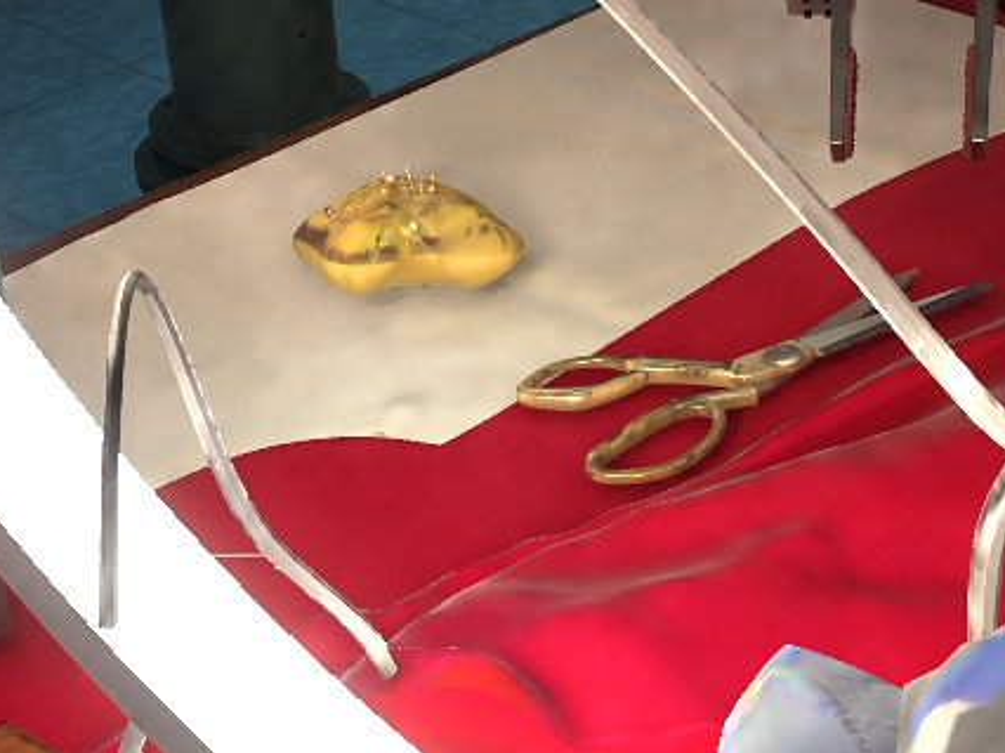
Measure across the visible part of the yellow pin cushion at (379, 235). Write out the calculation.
Real span ≈ 9.1 cm
Opposite edges: (292, 241), (511, 227)
Span in pixels = √((511 − 292)² + (241 − 227)²) = 219 px
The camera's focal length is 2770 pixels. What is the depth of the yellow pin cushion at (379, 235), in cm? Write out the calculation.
Depth = focal length × real span ÷ span in pixels = 2770 × 9.1 ÷ 219 = 115.1 cm
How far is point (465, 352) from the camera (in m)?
1.091
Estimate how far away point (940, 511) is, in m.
0.897
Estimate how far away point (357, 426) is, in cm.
105.3
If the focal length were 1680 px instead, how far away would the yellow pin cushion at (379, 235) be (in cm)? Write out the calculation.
Depth = focal length × real span ÷ span in pixels = 1680 × 9.1 ÷ 219 = 69.8 cm
